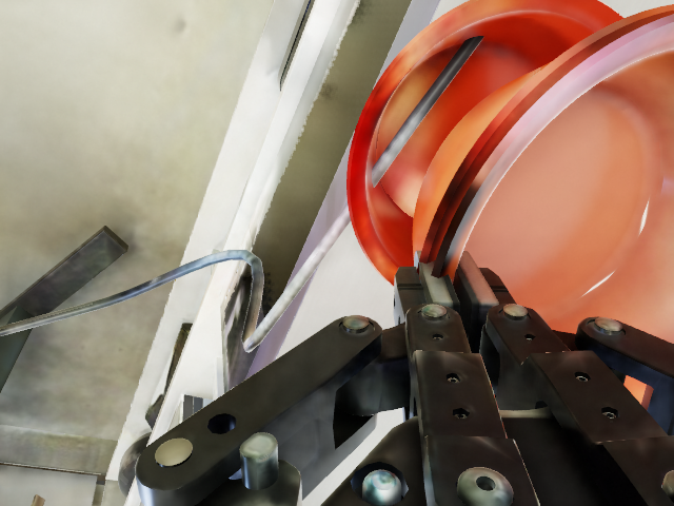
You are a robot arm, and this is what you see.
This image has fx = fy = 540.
How much distance separates the camera from the surface at (26, 277)?
A: 2.31 meters
B: 4.31 meters
C: 1.24 meters
D: 8.02 meters

C

What is the distance between the surface at (143, 300) and the surface at (99, 190), measured point to point?
A: 0.15 meters
B: 0.30 meters
C: 0.04 meters
D: 0.08 meters

B

Not the pixel distance, the real one: how far is the surface at (226, 63) from the surface at (439, 322)?
A: 10.34 meters
B: 2.34 meters
C: 4.92 meters
D: 1.11 meters

D

Can you estimate how far the surface at (563, 485) is from the surface at (26, 277)?
A: 0.86 meters
B: 1.38 meters
C: 0.53 meters

B

The surface at (143, 300) — depth?
A: 0.33 meters
B: 1.33 meters
C: 2.66 meters
D: 0.67 meters

B

